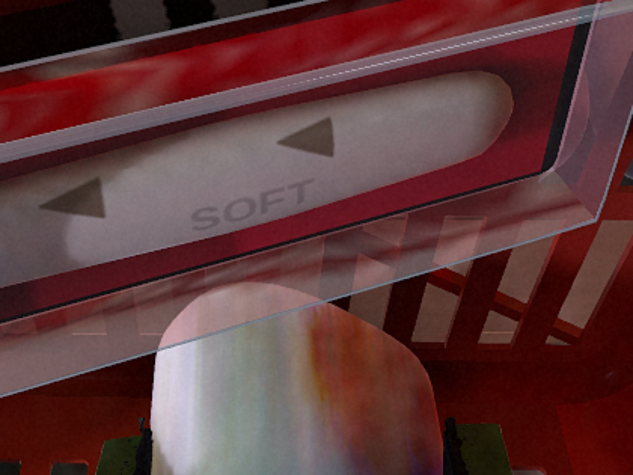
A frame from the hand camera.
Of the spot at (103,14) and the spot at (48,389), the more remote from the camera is the spot at (48,389).
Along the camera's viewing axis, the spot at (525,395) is 8.5 inches out.
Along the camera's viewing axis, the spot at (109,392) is 8.2 inches out.
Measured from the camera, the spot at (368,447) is 5.8 inches away.
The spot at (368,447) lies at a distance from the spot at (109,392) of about 3.2 inches.
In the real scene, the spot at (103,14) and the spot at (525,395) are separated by 5.7 inches, point to point.
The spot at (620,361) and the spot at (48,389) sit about 5.1 inches from each other.
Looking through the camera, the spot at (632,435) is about 8.1 inches away.
